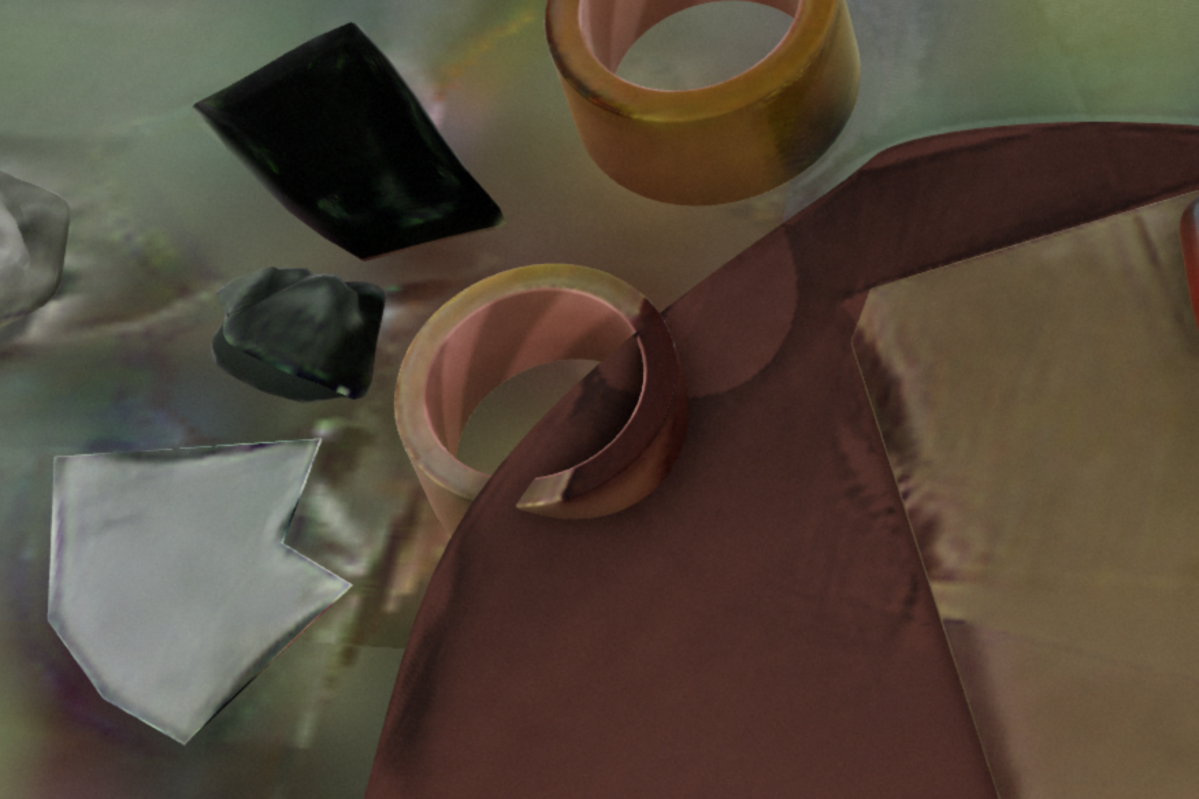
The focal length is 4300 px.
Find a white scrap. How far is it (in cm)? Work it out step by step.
Location: (170, 538)
Endpoints: (48, 605), (351, 584)
Span in pixels = sqrt((351 - 48)^2 + (605 - 584)^2) = 304 px
Physical span ≈ 11.1 cm
Distance from the camera = focal length * physical span / span in pixels = 4300 * 11.1 / 304 = 157.0 cm
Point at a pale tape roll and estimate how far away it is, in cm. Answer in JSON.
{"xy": [568, 324], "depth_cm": 151.2}
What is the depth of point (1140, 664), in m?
1.412
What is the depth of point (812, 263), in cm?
151.6
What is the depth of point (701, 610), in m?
1.458
